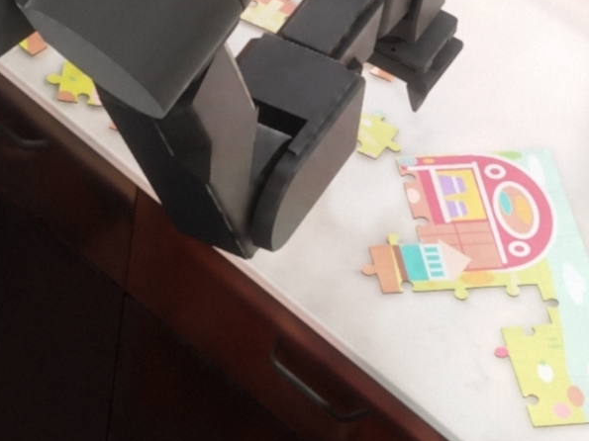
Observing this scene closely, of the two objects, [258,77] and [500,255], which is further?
[500,255]

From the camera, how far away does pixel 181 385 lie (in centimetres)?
316.2

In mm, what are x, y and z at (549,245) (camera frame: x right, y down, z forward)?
(222, 22, 3008)

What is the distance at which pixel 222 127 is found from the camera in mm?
2478

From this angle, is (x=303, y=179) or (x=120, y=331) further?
(x=120, y=331)

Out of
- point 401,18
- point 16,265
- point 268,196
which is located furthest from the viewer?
point 16,265

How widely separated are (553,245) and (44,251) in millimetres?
510

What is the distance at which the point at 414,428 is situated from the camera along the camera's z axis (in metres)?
2.922

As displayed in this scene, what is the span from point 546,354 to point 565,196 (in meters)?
0.192

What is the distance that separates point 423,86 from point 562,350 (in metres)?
0.253

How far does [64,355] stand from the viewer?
329.1cm

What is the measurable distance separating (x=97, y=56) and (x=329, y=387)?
756mm

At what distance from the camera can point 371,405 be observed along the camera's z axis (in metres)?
2.953

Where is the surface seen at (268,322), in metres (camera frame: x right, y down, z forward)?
(-0.022, 0.089, 3.009)

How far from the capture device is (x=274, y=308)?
299.1cm

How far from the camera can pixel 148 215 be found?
3.068 metres

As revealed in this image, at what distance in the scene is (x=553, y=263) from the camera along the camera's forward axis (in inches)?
117.87

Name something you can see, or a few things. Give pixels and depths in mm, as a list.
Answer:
- partly assembled jigsaw puzzle [486, 207]: 3032 mm
